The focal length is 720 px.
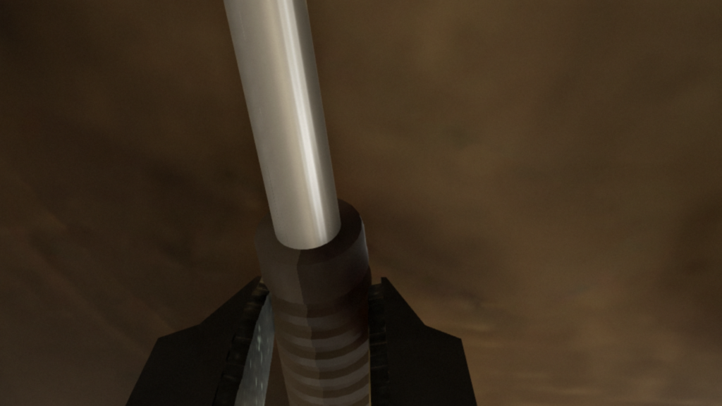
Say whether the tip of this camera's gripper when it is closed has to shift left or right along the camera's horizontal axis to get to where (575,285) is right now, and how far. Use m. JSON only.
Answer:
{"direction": "right", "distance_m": 0.053}

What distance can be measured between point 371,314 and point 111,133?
0.07m

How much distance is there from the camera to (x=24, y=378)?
8.29 inches

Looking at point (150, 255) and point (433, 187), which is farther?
point (150, 255)

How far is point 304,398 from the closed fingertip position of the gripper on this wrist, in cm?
2.3

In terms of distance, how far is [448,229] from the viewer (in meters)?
0.15

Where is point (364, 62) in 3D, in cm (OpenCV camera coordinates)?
(0.1, -2.5, 12.5)

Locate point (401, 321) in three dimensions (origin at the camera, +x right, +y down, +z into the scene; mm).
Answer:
(6, 19, 113)

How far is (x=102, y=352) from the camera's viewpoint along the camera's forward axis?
19.6 centimetres

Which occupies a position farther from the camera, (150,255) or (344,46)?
(150,255)

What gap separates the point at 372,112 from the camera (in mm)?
132

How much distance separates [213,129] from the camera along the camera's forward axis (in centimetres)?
14.0

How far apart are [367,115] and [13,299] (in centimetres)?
11.3

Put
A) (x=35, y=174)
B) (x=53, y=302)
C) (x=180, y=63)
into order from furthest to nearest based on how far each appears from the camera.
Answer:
(x=53, y=302), (x=35, y=174), (x=180, y=63)

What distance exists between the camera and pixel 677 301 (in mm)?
152

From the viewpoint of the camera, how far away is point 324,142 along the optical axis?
0.375 feet

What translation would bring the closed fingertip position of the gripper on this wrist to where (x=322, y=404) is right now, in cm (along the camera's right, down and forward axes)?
(0.0, 2.4, 0.3)

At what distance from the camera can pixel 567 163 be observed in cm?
13.3

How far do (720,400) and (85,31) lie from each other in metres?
0.16

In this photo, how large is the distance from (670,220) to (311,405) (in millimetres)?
80

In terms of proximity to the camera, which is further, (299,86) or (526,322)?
(526,322)

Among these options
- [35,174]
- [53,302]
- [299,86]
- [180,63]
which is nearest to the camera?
[299,86]

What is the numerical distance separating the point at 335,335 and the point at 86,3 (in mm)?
74

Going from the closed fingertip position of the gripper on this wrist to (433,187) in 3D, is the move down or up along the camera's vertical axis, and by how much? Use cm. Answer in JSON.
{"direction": "up", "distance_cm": 2.0}

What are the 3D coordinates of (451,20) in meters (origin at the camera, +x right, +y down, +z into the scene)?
(0.015, -0.030, 0.118)

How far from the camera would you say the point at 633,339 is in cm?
16.2
